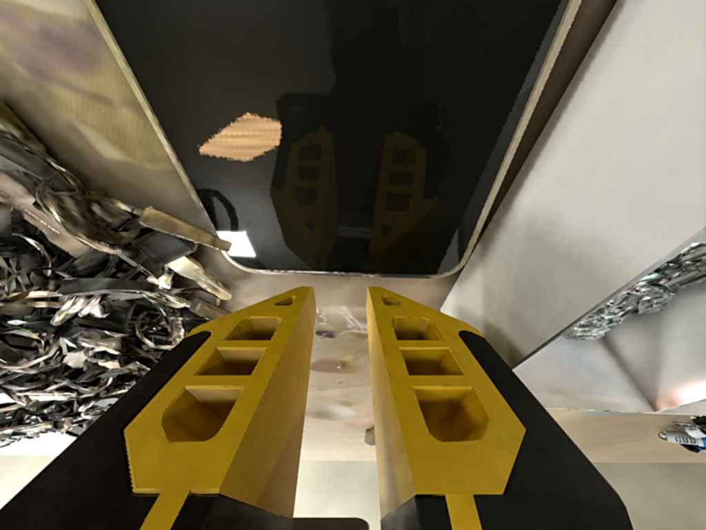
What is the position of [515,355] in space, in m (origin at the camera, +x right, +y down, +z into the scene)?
(0.045, 0.025, 0.069)

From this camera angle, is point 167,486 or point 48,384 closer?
point 167,486

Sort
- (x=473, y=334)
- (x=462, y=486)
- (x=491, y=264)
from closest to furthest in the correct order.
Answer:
(x=462, y=486)
(x=473, y=334)
(x=491, y=264)

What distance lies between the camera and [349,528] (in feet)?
0.342

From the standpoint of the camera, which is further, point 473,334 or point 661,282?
point 661,282

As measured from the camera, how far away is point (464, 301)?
10.2 cm

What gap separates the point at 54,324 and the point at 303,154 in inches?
4.01

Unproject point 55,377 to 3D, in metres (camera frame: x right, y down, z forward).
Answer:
(-0.148, 0.056, 0.124)

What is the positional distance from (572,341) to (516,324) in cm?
8.3

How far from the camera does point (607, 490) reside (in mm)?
31

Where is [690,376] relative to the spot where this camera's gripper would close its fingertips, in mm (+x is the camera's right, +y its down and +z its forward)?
(130, 30, 0)

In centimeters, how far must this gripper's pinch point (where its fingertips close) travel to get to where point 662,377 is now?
13.4

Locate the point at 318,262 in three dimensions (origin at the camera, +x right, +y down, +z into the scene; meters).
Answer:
(-0.013, -0.001, 0.092)

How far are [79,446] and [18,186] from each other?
8.8cm

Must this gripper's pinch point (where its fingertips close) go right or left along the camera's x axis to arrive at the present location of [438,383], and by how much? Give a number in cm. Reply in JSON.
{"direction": "right", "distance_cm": 2.1}

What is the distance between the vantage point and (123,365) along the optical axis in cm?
13.0

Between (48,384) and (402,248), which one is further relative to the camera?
(48,384)

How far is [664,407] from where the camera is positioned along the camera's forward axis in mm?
100

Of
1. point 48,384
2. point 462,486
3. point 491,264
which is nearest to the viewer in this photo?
point 462,486

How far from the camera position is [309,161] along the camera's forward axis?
64 millimetres

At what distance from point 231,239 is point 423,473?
0.269 feet

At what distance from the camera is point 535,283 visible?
6.4 centimetres

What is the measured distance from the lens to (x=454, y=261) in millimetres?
87

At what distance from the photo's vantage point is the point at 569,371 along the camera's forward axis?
11.1cm

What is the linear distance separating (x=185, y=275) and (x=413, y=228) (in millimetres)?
97

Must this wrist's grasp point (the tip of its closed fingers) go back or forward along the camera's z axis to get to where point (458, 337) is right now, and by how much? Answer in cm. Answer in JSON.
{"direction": "back", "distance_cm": 3.3}
